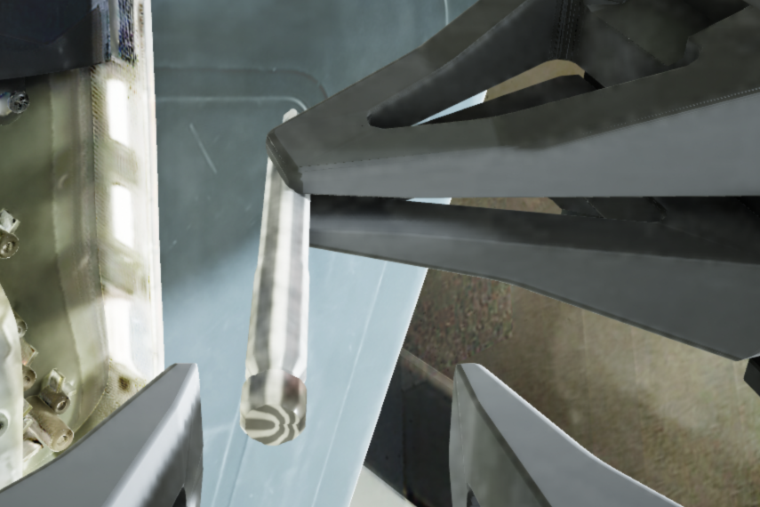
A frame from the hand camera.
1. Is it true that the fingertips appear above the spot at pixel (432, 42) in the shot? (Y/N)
N
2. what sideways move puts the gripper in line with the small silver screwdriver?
0.2 in left
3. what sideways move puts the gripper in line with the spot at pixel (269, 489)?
0.7 in left
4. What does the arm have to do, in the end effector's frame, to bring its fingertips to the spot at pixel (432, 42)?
0.7 in right / 0.8 in up / 2.9 in forward
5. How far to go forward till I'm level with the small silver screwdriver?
1.0 in
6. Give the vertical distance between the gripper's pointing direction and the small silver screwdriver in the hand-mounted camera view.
0.3 in up
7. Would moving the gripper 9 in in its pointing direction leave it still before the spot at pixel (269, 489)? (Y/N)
N
